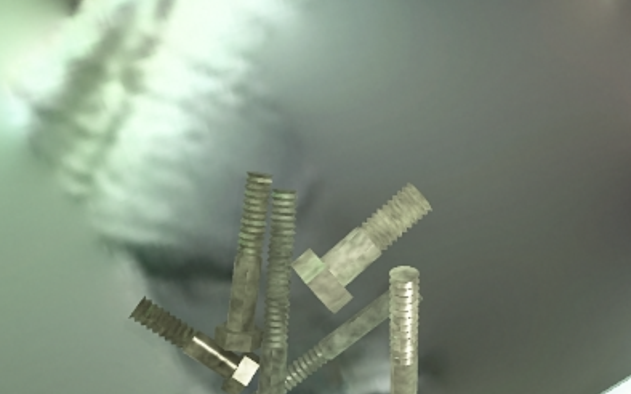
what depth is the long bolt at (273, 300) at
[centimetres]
14.4 centimetres, roughly.
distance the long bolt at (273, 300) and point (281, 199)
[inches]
Looks like 0.8 inches.
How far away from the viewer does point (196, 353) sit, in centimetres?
Roughly 14.5 centimetres from the viewpoint.
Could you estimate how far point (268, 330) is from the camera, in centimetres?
Maybe 14.4 centimetres.
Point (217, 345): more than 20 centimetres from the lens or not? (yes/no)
no
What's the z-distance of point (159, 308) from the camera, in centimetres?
About 14.6 centimetres.
